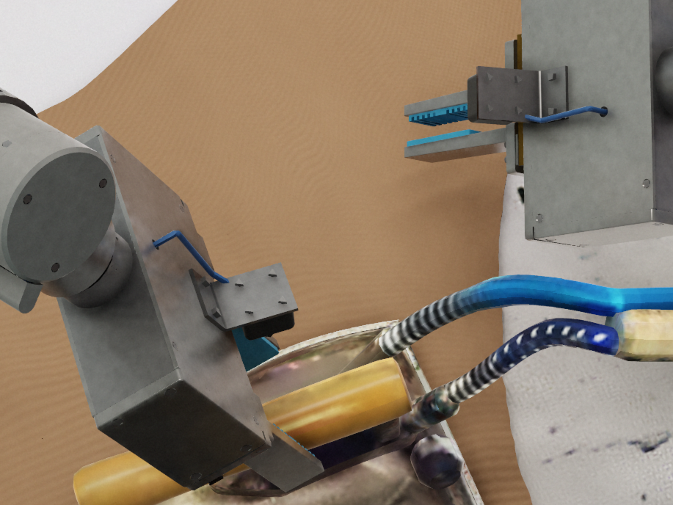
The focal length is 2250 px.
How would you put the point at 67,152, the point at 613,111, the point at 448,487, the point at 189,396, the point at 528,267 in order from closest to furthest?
1. the point at 67,152
2. the point at 189,396
3. the point at 613,111
4. the point at 448,487
5. the point at 528,267

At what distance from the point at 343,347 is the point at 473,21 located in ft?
0.752

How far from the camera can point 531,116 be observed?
1.137 meters

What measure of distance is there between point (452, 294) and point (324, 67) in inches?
9.21

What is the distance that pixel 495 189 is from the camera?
1.279 m

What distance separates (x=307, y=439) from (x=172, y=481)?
0.228 ft

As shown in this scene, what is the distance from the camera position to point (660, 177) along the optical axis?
109.2 cm

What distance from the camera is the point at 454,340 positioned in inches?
48.73

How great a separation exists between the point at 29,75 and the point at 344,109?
190 mm

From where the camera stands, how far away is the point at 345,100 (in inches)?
51.28

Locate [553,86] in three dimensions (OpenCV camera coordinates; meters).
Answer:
(0.110, -0.084, 1.137)

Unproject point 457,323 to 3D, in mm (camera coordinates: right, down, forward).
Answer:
(67, 39, 1242)

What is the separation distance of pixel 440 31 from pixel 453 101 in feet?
0.420

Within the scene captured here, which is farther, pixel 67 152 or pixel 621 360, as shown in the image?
pixel 621 360

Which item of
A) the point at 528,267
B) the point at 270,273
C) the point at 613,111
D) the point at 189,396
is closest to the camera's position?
the point at 189,396

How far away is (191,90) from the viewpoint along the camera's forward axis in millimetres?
1311

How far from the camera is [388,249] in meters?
1.262

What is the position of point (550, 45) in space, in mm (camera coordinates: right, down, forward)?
(109, -105, 1144)

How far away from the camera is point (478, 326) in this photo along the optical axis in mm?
1242

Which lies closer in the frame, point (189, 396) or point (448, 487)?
point (189, 396)

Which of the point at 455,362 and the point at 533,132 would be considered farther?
the point at 455,362

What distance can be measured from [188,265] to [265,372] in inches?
7.77

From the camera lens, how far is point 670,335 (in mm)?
1071
